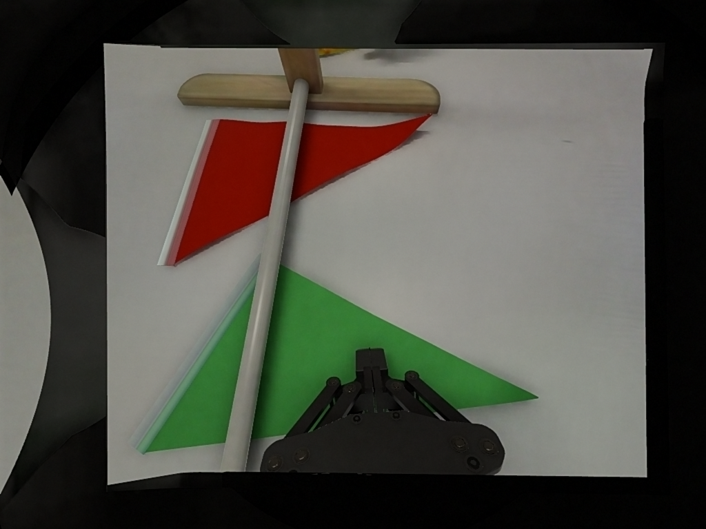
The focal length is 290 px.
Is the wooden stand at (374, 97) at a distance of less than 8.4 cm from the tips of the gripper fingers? Nope
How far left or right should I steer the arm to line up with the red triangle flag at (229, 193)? 10.4 cm to the left
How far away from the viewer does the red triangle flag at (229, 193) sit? Around 22.4 cm
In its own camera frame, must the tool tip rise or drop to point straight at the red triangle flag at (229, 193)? Up
